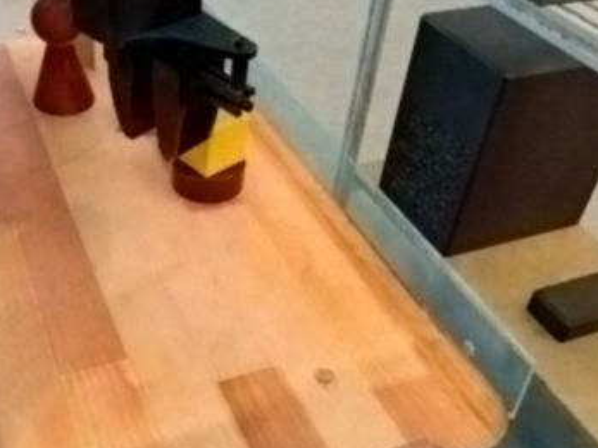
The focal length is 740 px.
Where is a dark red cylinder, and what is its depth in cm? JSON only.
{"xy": [221, 190], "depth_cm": 38.8}
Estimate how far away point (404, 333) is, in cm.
32.9
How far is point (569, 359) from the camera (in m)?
0.809
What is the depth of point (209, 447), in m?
0.279
